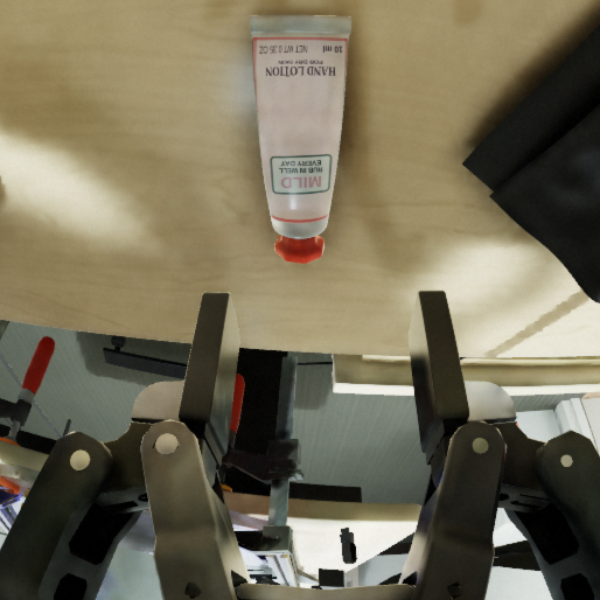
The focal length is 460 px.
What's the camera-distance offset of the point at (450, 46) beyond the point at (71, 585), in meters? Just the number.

0.04

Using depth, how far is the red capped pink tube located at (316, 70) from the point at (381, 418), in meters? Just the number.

1.87

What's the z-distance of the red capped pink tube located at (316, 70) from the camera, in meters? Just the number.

0.12

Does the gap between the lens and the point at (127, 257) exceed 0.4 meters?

No.

